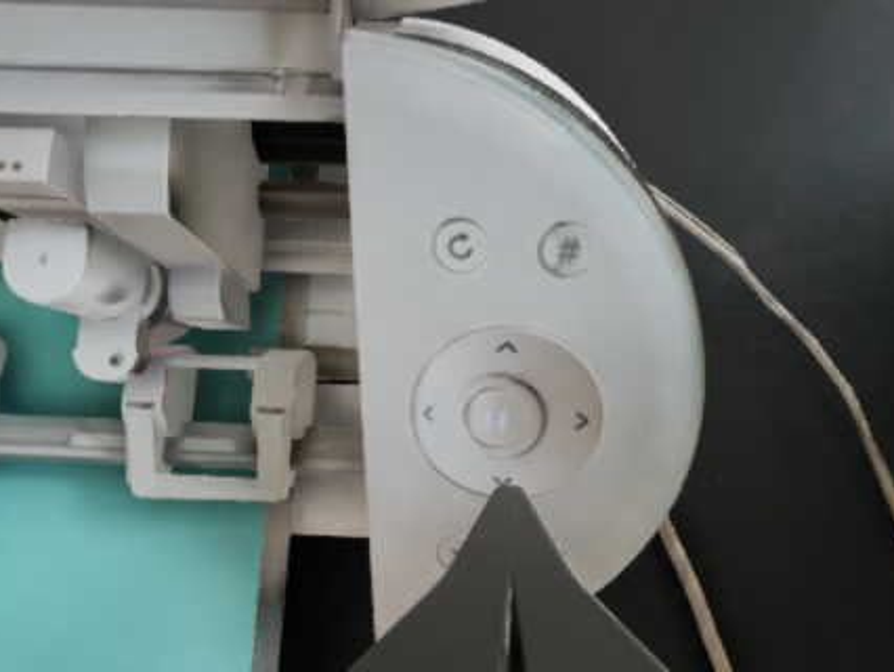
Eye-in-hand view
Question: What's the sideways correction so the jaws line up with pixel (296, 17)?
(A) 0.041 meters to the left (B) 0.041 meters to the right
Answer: A

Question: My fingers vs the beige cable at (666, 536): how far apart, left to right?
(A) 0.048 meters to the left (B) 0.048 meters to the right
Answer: B

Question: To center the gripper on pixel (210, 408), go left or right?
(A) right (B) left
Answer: B

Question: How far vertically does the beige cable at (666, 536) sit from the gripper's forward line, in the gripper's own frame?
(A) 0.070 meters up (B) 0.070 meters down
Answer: B

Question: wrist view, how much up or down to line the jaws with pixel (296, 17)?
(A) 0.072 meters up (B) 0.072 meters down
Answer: A

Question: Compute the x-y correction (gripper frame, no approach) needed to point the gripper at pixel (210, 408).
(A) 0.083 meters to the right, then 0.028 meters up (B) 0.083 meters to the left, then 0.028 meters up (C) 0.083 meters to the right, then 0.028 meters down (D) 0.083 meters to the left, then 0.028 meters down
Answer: D

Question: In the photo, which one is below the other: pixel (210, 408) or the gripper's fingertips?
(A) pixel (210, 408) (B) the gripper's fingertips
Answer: B

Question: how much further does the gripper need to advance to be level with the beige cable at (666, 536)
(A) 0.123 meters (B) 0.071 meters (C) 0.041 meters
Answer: B

